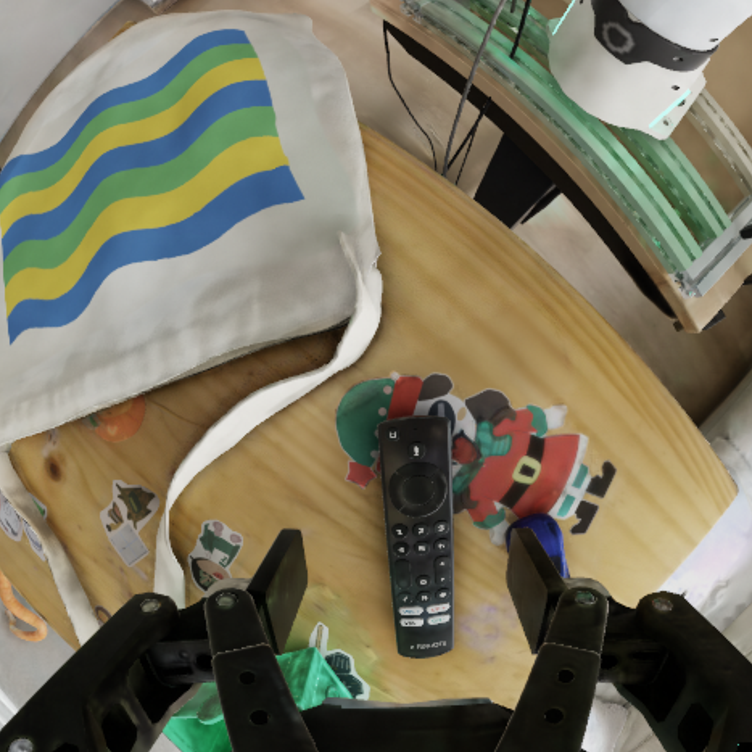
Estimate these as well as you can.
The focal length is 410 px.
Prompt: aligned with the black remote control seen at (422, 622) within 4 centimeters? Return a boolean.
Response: false

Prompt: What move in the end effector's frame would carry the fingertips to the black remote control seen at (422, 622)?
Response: In the end effector's own frame, reaching the black remote control seen at (422, 622) takes a move of 1.0 centimeters to the right, 9.5 centimeters down and 7.2 centimeters forward.

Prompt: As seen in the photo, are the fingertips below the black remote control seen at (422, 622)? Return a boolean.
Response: False.

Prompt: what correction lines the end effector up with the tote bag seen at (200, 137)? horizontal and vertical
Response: Translate 12.0 centimeters to the left and 19.4 centimeters up.

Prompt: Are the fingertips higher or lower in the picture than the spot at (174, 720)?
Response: The fingertips are higher in the picture.

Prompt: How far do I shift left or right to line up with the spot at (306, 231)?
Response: Roughly 5.2 centimeters to the left.

